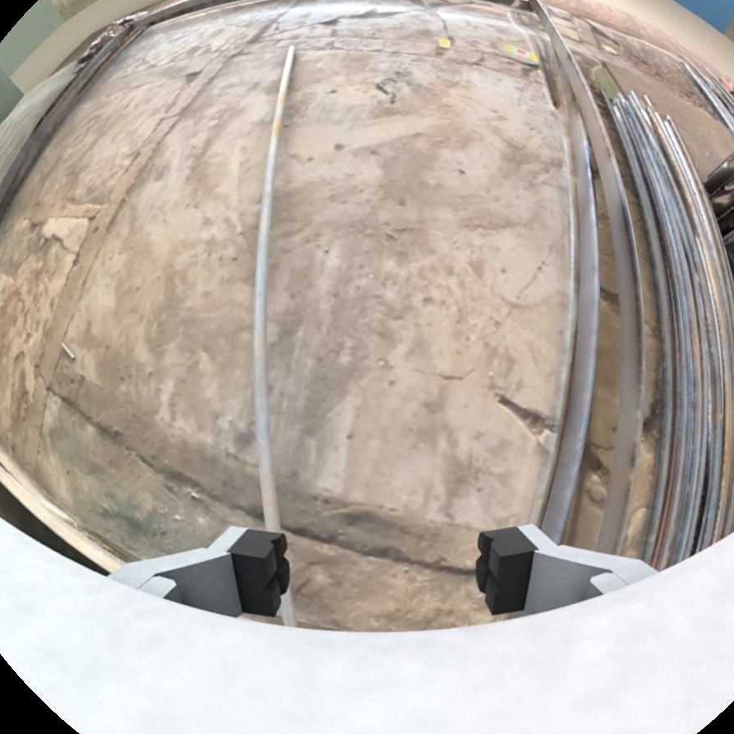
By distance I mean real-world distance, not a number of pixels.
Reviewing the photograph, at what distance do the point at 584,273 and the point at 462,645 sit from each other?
34.8 centimetres

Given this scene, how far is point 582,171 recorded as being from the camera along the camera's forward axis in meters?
0.291

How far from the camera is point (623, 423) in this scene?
22.7cm

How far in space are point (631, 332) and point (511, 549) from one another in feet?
0.863

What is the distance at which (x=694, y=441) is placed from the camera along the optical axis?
240 millimetres

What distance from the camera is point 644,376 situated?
0.210 metres

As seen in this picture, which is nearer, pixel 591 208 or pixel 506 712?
pixel 506 712

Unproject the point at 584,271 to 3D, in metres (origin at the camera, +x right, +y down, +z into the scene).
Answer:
(0.216, -0.094, 0.281)

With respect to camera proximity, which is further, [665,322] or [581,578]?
[665,322]

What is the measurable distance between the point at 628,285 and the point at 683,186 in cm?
25.6

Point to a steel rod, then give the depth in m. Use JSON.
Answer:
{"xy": [697, 216], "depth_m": 0.255}

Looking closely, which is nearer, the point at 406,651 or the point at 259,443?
the point at 406,651

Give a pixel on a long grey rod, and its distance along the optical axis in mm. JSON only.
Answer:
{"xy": [265, 213], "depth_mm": 292}

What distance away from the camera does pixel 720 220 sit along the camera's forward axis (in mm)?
266

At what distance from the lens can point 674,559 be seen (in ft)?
0.736

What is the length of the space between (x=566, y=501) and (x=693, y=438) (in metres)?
0.192

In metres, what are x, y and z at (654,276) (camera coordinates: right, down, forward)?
(0.334, -0.101, 0.285)

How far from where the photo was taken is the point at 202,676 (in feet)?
0.069

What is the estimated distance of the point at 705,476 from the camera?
0.755ft
